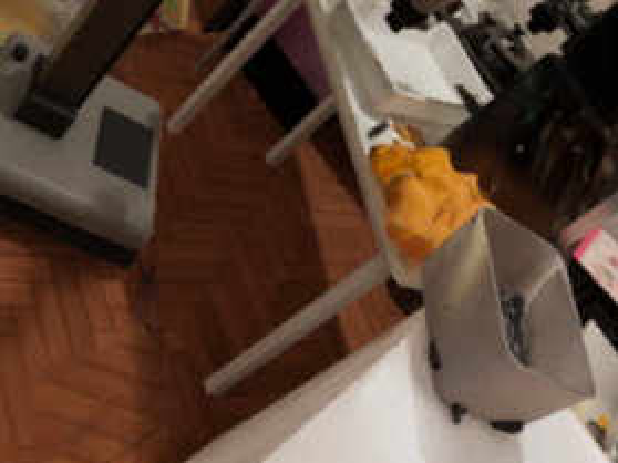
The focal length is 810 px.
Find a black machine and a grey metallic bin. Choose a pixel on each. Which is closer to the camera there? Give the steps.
Black machine: pixel (528, 173), depth ≈ 160.2 cm
Grey metallic bin: pixel (475, 357), depth ≈ 110.2 cm
Depths: 110.2 < 160.2
Closer to the camera: grey metallic bin
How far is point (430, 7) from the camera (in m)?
1.351
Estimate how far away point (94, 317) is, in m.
1.780
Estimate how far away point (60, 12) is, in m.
2.330
